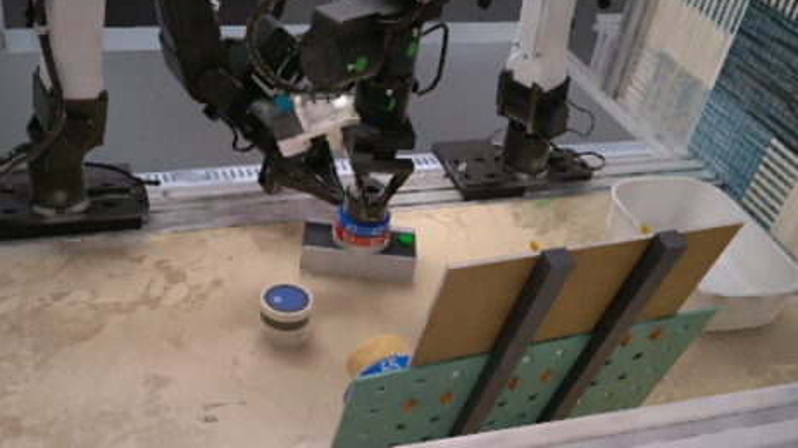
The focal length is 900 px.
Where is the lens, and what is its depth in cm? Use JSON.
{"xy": [290, 314], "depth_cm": 90.5}
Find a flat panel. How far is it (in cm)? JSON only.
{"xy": [443, 335], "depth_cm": 61.1}
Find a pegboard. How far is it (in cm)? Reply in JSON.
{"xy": [583, 360], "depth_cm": 70.1}
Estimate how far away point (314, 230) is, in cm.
104.8
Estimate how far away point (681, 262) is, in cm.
64.9
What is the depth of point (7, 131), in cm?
119.2
